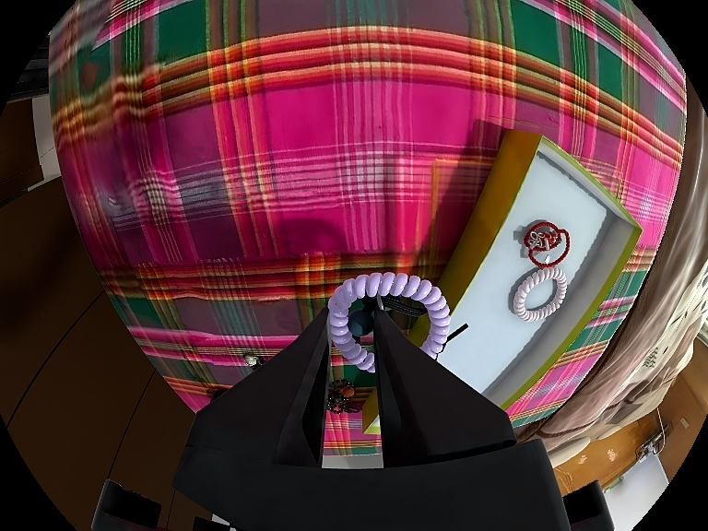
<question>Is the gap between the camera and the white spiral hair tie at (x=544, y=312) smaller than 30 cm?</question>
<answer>yes</answer>
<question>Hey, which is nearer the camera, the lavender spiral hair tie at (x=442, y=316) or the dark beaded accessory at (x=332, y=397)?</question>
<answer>the lavender spiral hair tie</answer>
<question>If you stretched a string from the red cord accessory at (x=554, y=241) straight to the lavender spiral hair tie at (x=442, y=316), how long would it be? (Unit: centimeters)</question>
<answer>Best guess: 11.2 cm.</answer>
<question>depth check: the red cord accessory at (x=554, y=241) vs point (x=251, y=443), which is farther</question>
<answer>The red cord accessory at (x=554, y=241) lies farther out.</answer>
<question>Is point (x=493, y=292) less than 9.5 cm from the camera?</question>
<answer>no</answer>
